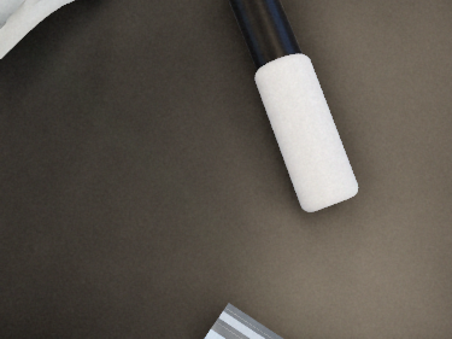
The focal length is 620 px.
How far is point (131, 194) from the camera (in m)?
0.193
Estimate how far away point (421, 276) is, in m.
0.191
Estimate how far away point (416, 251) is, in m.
0.192
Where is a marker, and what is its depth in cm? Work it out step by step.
Location: (265, 44)
Endpoints: (260, 95), (315, 75)
Size in pixels = sqrt((315 - 260)**2 + (95 - 75)**2) = 59 px
True size ~ 1.7 cm
Distance = focal length * true size / size in pixels = 620 * 1.7 / 59 = 17.9 cm
